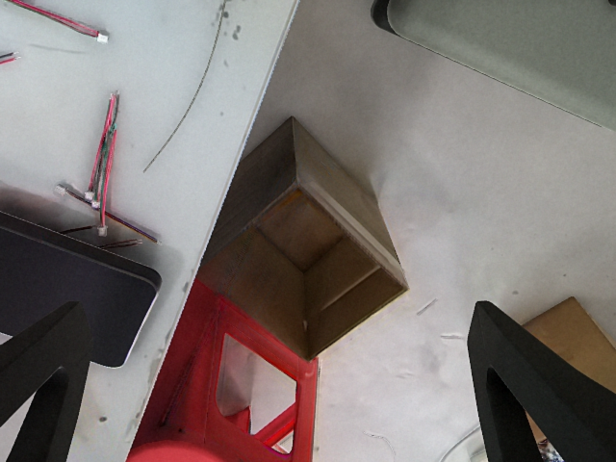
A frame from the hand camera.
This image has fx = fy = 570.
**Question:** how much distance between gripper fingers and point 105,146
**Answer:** 0.187 m

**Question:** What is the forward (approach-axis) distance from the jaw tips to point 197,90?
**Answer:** 0.164 m

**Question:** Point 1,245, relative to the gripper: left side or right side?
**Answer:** Left

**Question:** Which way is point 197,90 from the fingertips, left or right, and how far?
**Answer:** Left: 0.046 m

